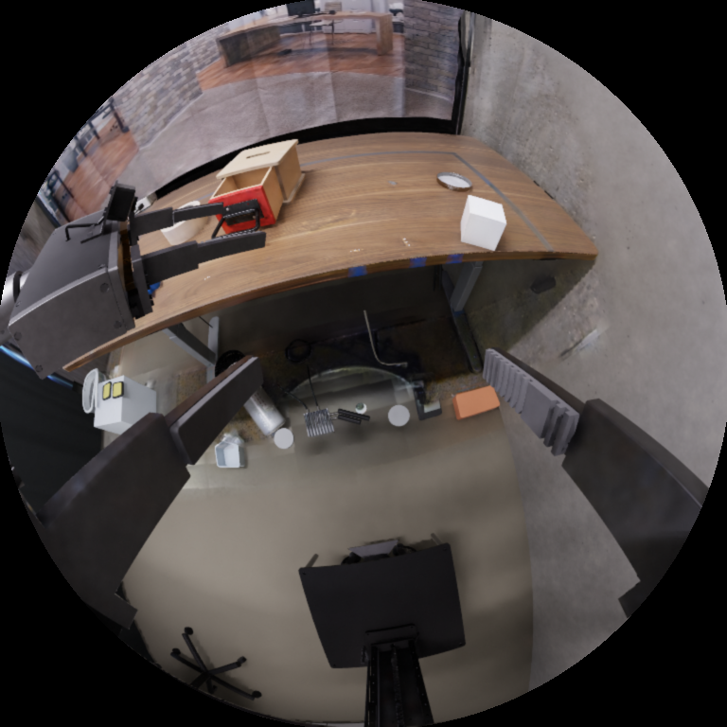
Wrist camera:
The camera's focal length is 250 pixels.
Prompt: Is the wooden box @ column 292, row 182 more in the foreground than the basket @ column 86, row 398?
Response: Yep.

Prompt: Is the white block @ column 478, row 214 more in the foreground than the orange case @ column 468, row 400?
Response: Yep.

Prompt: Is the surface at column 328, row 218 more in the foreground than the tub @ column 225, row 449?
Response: Yep.

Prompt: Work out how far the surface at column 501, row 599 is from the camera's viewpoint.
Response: 0.728 meters.

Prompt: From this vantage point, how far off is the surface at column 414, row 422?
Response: 1.125 meters.

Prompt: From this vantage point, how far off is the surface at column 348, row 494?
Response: 1.011 meters.

